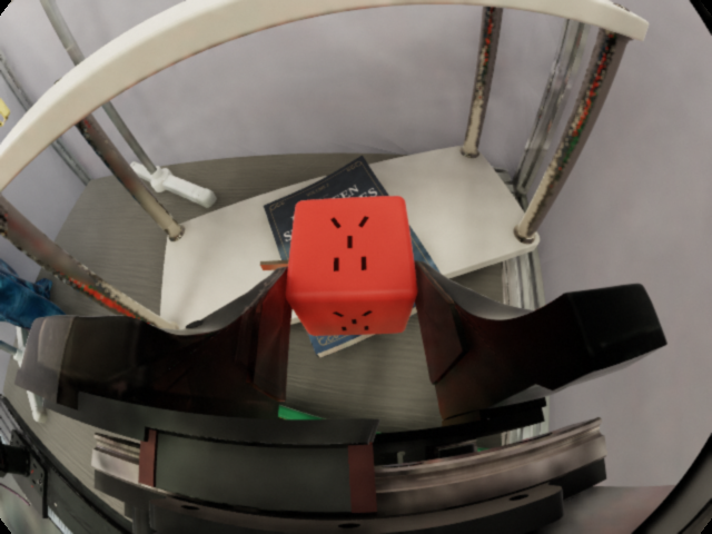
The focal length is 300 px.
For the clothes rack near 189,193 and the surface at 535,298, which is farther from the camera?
The clothes rack near 189,193 sits farther back.
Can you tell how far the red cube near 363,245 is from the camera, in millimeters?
Roughly 142 mm.
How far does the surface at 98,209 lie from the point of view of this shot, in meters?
Maybe 0.58 m.
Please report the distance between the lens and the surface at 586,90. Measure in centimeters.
16 cm.
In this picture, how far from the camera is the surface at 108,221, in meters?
Somewhere near 0.55 m.
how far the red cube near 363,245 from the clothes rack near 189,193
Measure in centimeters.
Approximately 51 cm.
